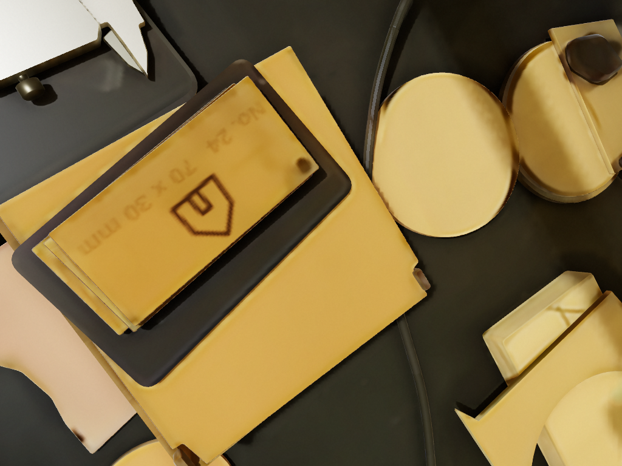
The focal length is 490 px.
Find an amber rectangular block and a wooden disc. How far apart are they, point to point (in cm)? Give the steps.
Amber rectangular block: pixel (137, 226), depth ≈ 13.3 cm
Wooden disc: pixel (567, 158), depth ≈ 23.0 cm
Difference in the image plane ≈ 16.9 cm
Depth difference = 23.0 − 13.3 = 9.7 cm
Total distance = √(difference in the image plane² + depth difference²) = √(16.9² + 9.7²) = 19.5 cm
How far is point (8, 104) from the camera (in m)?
0.16
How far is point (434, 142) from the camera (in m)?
0.21
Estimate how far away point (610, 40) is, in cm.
23.3
